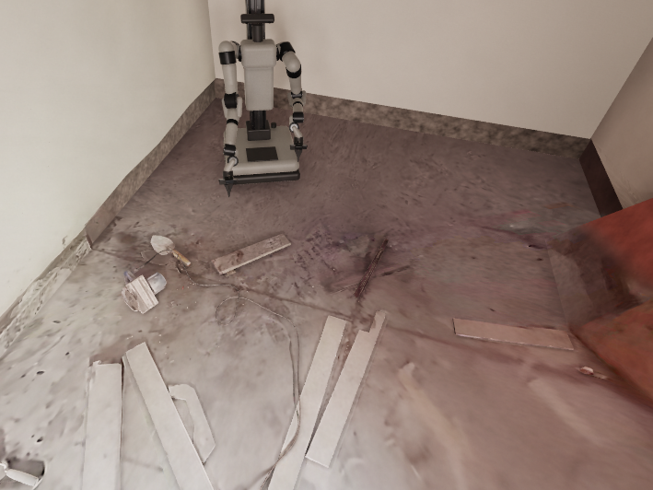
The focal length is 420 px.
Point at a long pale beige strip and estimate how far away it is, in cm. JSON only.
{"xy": [309, 395], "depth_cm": 181.7}
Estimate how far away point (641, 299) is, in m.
1.964
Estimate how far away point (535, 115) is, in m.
3.091
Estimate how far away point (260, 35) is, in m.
2.307
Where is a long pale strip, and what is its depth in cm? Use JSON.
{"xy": [104, 464], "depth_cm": 159.4}
